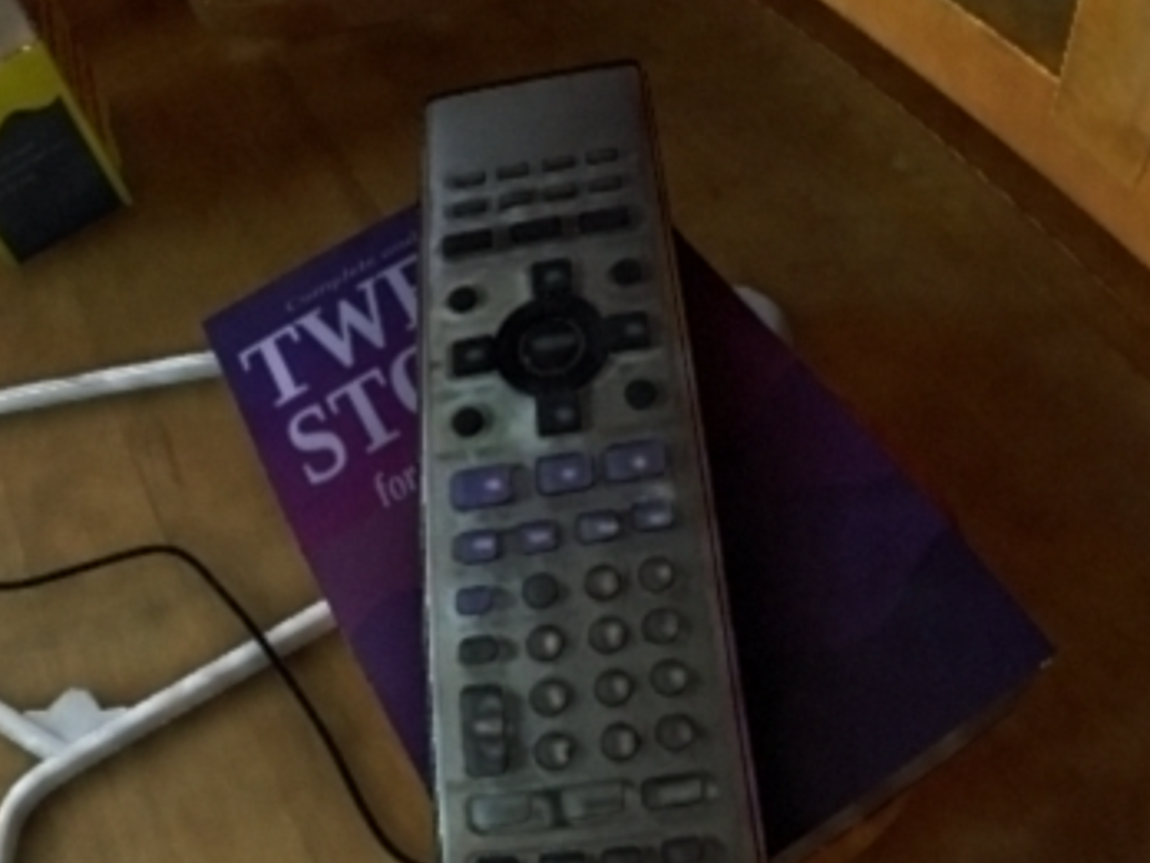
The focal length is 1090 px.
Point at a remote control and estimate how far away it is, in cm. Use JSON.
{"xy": [546, 173], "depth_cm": 21.3}
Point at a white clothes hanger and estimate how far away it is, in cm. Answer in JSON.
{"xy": [74, 715], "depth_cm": 26.4}
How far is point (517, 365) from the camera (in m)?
0.194
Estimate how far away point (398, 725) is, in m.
0.185
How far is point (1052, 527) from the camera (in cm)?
28.4
